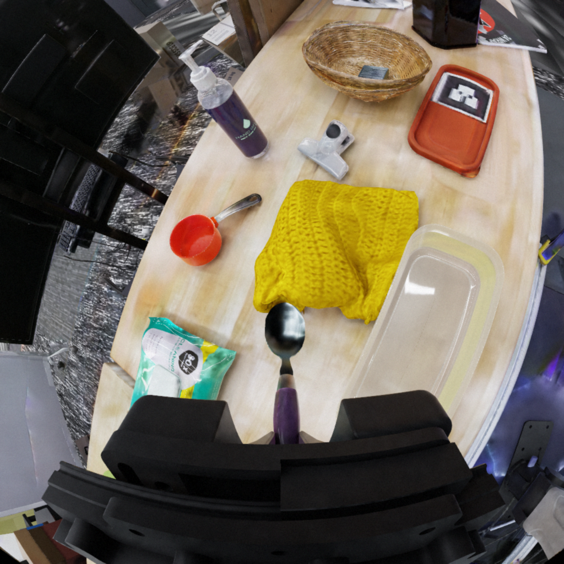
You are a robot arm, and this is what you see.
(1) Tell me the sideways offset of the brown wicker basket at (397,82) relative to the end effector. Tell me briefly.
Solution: Probably 148 mm right.
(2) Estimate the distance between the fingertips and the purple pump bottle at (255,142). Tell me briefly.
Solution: About 384 mm from the purple pump bottle.
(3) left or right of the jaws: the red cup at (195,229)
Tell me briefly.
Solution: Hmm, left.
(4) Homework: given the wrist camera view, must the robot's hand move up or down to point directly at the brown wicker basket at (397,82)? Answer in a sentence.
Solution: Camera frame says up.
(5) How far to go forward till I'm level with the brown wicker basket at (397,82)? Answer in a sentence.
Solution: I'd say 235 mm.
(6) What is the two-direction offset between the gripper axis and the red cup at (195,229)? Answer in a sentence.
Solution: It's 139 mm left and 76 mm up in the gripper's frame.
